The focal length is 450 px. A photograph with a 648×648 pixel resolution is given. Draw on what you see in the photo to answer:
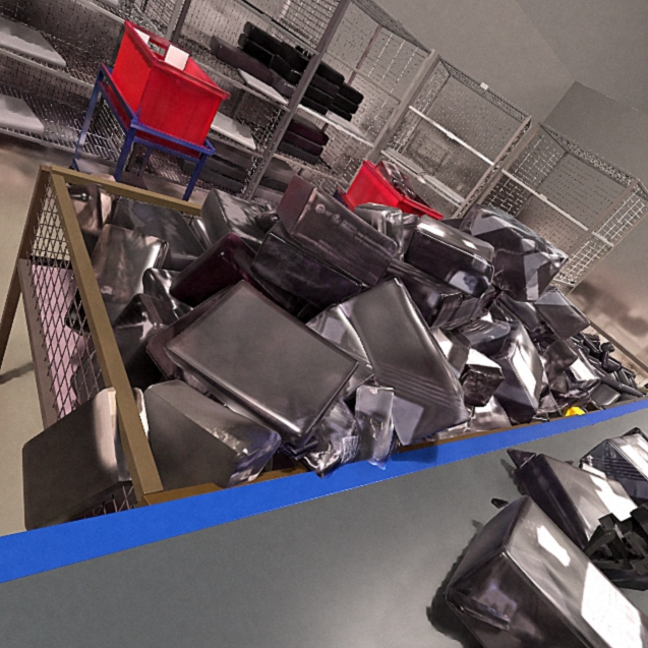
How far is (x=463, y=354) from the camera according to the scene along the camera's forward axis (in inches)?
50.52

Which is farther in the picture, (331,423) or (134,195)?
(134,195)

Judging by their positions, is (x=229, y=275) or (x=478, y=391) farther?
(x=478, y=391)

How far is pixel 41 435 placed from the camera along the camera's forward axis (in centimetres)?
84.3

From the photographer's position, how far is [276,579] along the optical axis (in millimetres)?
617

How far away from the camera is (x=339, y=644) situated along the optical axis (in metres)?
0.595

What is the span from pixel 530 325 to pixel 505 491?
2.965 ft

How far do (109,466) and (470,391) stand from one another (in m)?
0.986

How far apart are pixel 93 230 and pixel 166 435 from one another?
777mm

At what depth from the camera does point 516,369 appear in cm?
150.2

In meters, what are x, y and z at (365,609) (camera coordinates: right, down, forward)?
(0.060, 0.411, 0.653)

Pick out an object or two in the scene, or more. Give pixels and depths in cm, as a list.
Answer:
- boxy dark parcel (306,216): 87.3 cm
- flat dark parcel (269,387): 79.1 cm

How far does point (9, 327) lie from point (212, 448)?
46.19 inches

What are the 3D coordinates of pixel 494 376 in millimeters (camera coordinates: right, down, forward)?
(497, 154, 1317)

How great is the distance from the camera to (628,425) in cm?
204.5

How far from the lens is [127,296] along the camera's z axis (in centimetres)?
109.9

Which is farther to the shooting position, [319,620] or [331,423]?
[331,423]

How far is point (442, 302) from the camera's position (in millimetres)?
1106
